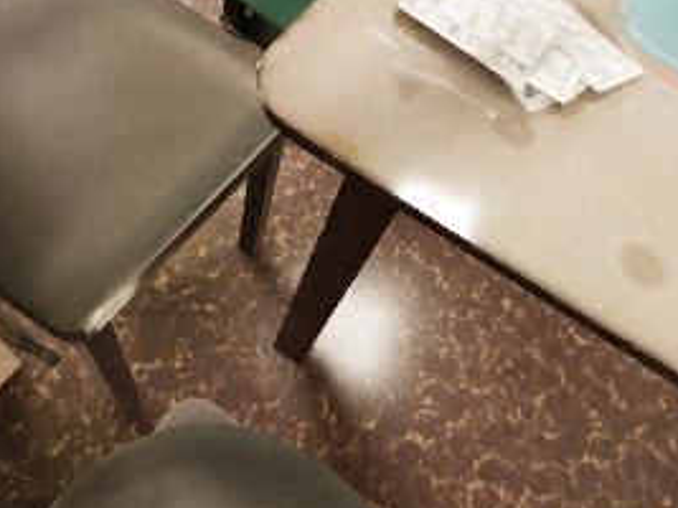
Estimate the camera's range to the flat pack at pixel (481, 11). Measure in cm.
44.1 cm.
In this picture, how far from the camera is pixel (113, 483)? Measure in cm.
53.3 cm.
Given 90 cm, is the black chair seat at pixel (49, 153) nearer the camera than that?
Yes.
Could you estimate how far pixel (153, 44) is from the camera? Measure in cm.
70.8 cm.
